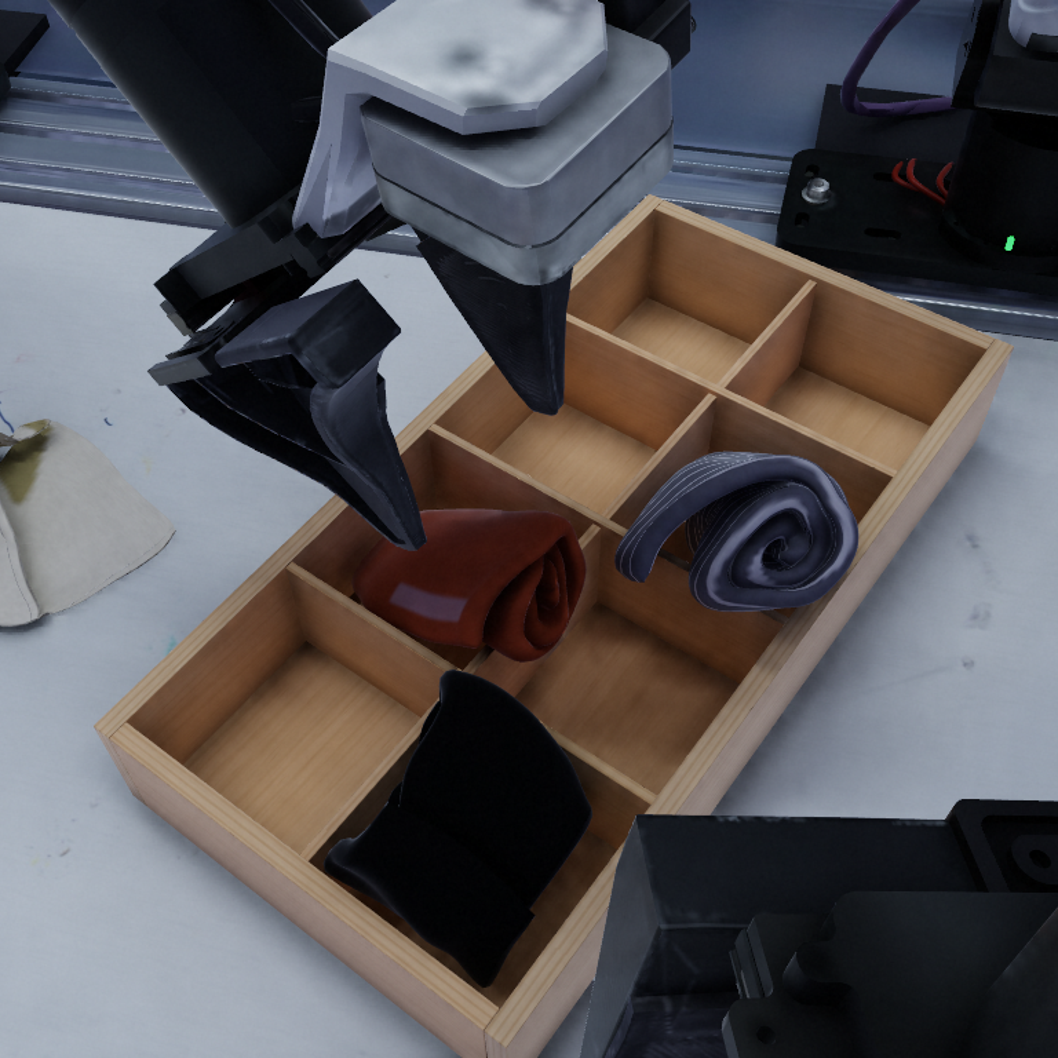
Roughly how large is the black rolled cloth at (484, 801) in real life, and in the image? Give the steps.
Actual size ≈ 6.7 cm
Edges: (407, 922), (537, 719)
Size in the image = √((537 - 407)² + (922 - 719)²) = 241 px
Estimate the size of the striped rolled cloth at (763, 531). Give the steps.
Actual size ≈ 6.8 cm
Edges: (627, 531), (858, 531)
Size in the image = 858 - 627 = 231 px
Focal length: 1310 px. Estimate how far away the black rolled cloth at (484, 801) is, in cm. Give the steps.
Distance = focal length · actual size / size in the image = 1310 · 6.7 / 241 = 36.4 cm
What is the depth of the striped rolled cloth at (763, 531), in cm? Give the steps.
Distance = focal length · actual size / size in the image = 1310 · 6.8 / 231 = 38.6 cm
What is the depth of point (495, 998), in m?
0.386
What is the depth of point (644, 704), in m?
0.445
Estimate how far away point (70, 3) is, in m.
0.279
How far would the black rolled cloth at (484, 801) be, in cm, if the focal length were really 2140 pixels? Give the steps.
Distance = focal length · actual size / size in the image = 2140 · 6.7 / 241 = 59.5 cm
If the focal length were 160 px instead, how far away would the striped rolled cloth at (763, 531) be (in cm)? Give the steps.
Distance = focal length · actual size / size in the image = 160 · 6.8 / 231 = 4.7 cm
